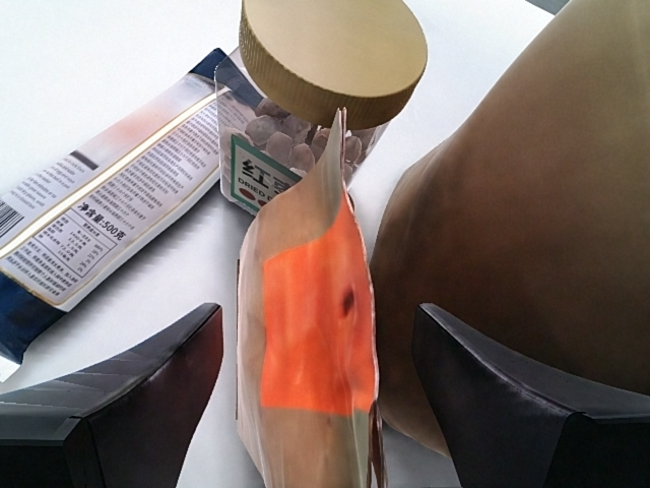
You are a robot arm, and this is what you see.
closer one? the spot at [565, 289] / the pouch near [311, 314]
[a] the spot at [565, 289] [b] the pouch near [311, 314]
a
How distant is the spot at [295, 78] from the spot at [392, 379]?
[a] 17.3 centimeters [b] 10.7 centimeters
a
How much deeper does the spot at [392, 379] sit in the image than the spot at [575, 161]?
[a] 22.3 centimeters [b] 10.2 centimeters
b
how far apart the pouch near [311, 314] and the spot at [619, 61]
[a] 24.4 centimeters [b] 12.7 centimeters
b
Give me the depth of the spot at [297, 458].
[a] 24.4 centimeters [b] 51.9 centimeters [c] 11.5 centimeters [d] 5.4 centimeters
c
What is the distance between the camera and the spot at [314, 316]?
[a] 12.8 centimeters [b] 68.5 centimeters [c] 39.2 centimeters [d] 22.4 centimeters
a
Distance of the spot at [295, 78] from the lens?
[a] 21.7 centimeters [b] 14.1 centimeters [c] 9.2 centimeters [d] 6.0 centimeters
b
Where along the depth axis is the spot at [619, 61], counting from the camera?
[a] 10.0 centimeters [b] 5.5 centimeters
a
